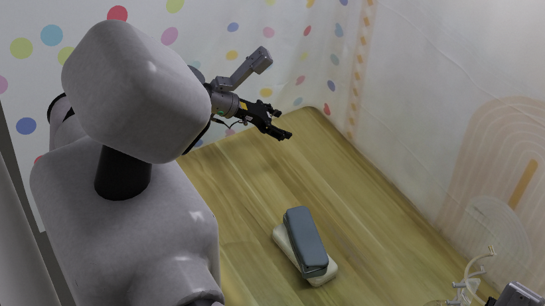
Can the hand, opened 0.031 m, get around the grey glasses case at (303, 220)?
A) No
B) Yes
A

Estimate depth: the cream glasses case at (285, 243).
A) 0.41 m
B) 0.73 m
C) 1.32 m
C

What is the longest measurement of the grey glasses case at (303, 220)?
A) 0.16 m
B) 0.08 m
A

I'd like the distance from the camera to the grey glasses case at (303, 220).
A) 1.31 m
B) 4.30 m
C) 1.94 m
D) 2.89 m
A

